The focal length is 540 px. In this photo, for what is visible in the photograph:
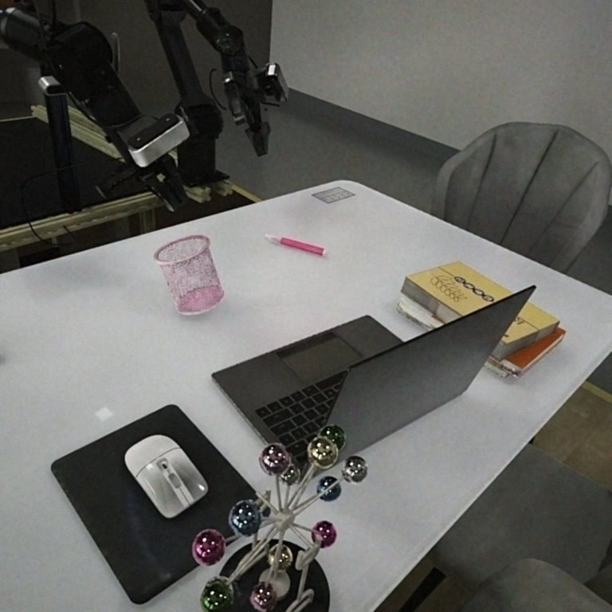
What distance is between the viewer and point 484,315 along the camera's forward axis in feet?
1.903

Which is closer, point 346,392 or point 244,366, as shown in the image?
point 346,392

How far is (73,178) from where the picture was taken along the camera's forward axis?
1.144 m

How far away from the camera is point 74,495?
22.04 inches

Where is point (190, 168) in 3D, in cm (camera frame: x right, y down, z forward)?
(-27.8, -33.0, 128.7)

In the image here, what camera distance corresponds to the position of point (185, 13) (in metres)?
1.224

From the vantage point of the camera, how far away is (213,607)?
1.206ft

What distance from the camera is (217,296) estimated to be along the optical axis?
0.853m

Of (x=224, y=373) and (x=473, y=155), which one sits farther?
(x=473, y=155)

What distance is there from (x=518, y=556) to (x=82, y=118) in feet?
5.350

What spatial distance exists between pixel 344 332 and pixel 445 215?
90.4 cm

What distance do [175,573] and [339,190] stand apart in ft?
3.362

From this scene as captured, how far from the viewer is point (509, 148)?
1.543m

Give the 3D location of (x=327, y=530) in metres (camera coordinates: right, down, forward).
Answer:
(0.019, 0.196, 0.468)

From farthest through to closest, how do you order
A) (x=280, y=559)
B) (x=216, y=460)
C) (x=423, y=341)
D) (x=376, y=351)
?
(x=376, y=351) > (x=216, y=460) > (x=423, y=341) > (x=280, y=559)

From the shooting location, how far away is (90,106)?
67.6 cm

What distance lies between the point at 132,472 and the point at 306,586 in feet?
0.718
